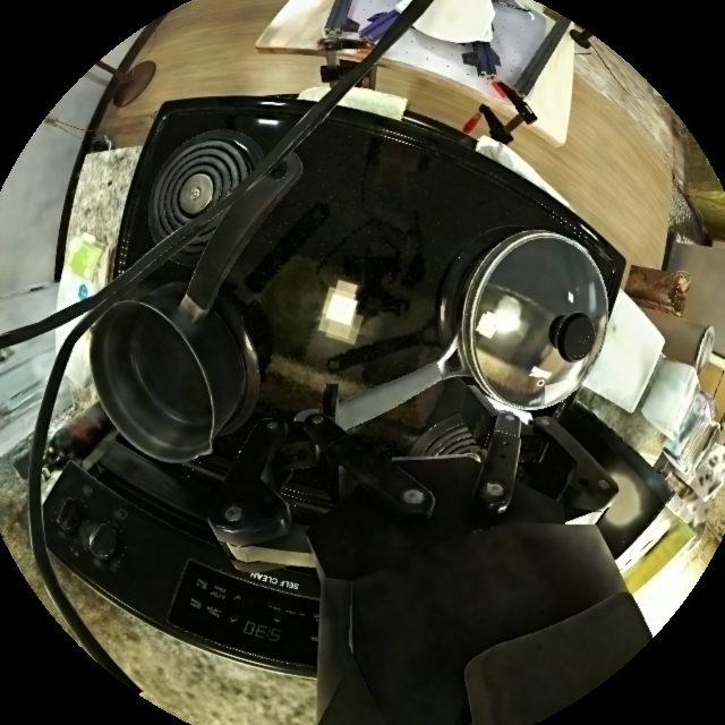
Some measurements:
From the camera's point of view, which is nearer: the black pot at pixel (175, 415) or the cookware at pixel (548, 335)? The cookware.
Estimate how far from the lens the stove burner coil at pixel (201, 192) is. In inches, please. 10.0 inches.
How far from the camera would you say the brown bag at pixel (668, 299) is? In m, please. 0.798 meters.
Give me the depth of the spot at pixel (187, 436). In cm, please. 33.0 centimeters.
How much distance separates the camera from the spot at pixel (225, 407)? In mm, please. 281 millimeters.
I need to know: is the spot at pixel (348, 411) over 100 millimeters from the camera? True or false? True.
